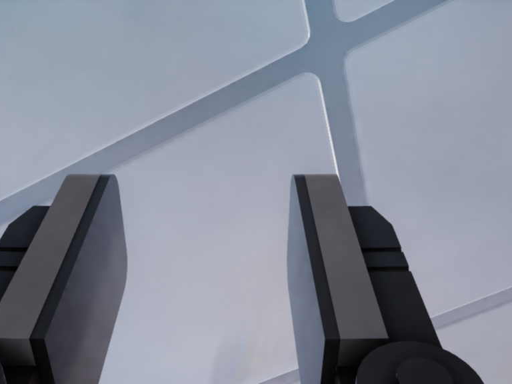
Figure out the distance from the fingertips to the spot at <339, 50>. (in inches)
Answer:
3.0 inches
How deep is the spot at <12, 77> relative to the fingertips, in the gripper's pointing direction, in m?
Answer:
0.065 metres
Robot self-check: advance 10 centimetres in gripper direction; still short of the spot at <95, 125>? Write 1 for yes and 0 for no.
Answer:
0
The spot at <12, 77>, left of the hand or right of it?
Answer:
left
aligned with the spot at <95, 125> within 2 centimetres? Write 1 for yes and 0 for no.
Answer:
0
